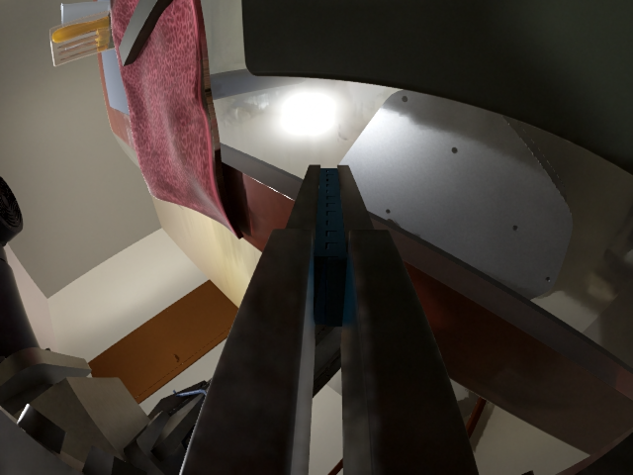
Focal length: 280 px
> Let me know the depth of the pink patterned cloth seen at (162, 126). (in millimeters)
312 mm
> how far apart pixel (151, 184) and the clear plastic container seen at (98, 28)
(in millimeters)
296 mm
> I'm trying to tell which is farther from the camera, pixel (146, 114) or pixel (228, 190).
pixel (146, 114)
> As seen in the photo, which lies farther from the camera: pixel (251, 242) or pixel (151, 184)?
pixel (151, 184)
> So how far away from us is the clear plastic container seen at (98, 28) in this picture in millimeters?
247 mm
> Determine whether pixel (314, 392) or pixel (164, 57) is closer to the camera.
pixel (164, 57)
> camera to pixel (160, 127) distance pls
(in millimeters)
318 mm
